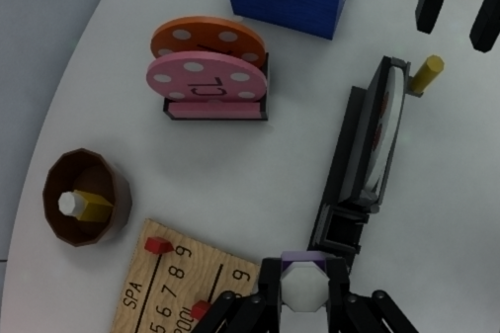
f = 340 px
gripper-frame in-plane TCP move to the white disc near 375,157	49 mm right, 17 mm up
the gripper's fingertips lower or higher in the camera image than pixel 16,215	lower
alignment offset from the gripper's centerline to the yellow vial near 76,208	191 mm left, 34 mm down
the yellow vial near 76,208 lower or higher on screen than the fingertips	higher
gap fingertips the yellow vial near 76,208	214 mm
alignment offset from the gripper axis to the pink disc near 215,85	72 mm left, 55 mm up
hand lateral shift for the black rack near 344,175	39 mm right
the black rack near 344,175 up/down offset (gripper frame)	32 mm down
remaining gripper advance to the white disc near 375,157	90 mm
